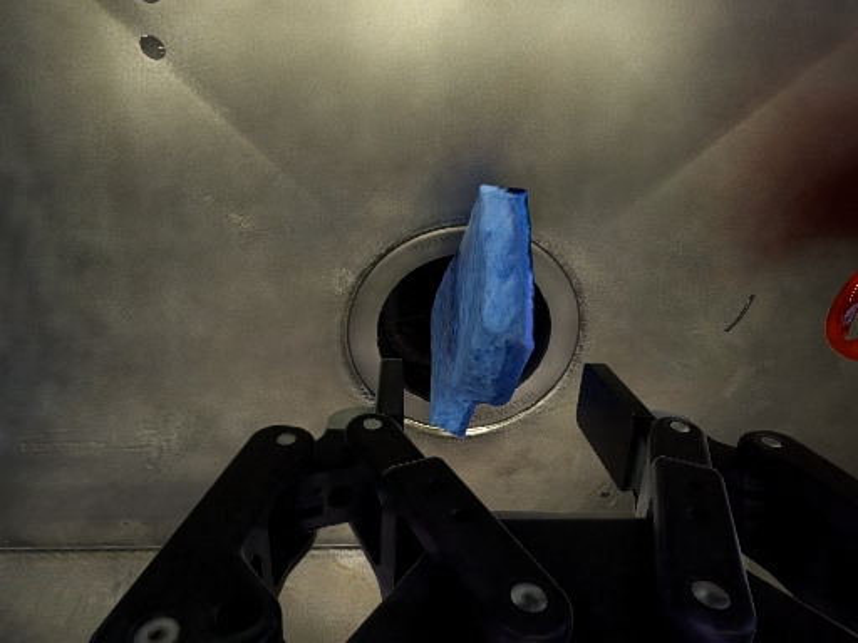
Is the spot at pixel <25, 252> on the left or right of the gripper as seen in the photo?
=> Left.
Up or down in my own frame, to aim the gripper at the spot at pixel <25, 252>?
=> Up.
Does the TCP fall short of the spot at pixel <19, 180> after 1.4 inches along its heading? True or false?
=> True.
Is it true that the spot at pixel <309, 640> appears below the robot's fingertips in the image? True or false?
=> True.
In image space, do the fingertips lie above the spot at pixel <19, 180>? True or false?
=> False.
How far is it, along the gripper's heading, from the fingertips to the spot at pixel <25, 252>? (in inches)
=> 3.2 inches.
